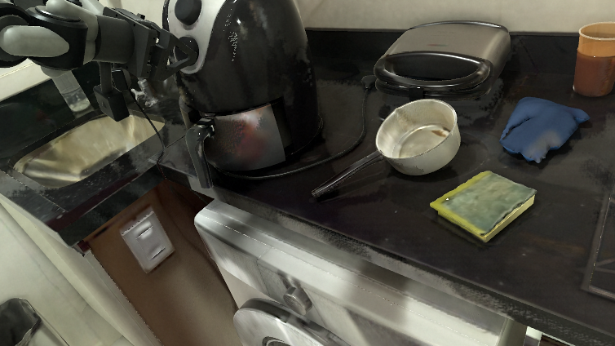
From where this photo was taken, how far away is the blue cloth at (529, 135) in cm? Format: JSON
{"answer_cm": 61.3}

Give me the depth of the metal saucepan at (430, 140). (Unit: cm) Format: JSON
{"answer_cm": 65.8}

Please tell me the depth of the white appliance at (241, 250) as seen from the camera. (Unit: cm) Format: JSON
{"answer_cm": 72.0}

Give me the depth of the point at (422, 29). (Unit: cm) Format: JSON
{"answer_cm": 86.0}

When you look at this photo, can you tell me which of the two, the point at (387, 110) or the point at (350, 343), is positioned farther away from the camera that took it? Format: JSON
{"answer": "point at (387, 110)"}

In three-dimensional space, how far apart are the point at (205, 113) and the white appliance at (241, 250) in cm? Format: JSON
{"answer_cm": 25.6}

